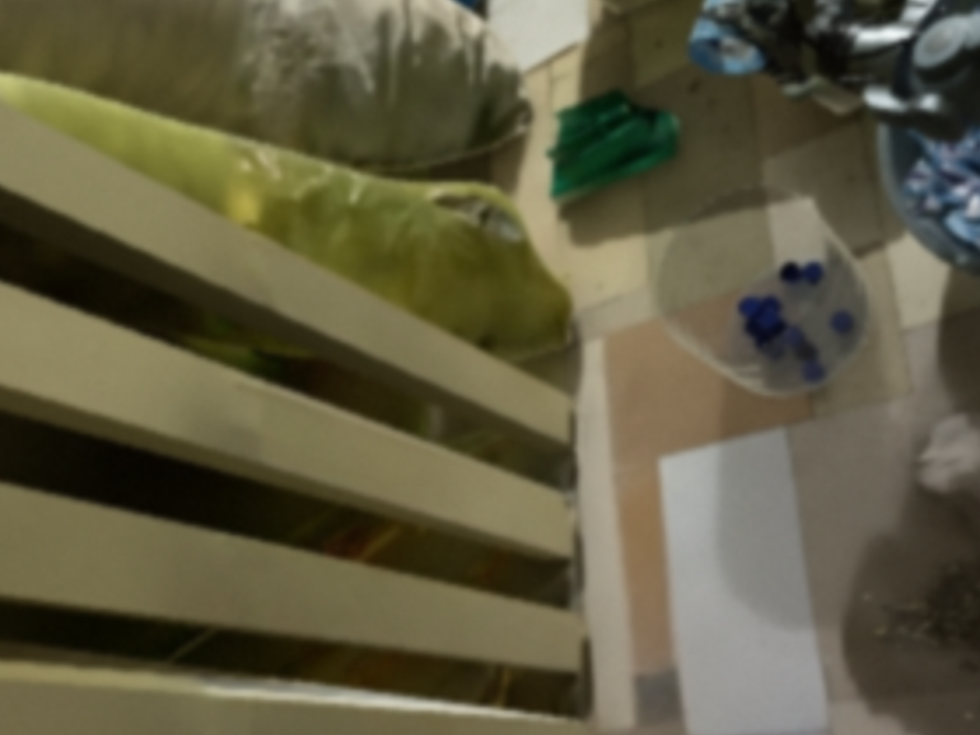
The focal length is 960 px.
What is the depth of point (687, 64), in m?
1.589
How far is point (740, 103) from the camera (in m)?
1.503
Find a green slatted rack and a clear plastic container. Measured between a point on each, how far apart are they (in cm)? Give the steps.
Green slatted rack: pixel (614, 134), depth ≈ 155.4 cm
Clear plastic container: pixel (691, 295), depth ≈ 133.7 cm
Difference across the image ≈ 30.6 cm
Depth difference = 155.4 - 133.7 = 21.7 cm
Total distance = √(difference across the image² + depth difference²) = √(30.6² + 21.7²) = 37.5 cm
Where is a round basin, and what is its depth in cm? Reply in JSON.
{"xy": [897, 145], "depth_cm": 117.1}
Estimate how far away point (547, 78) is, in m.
1.788
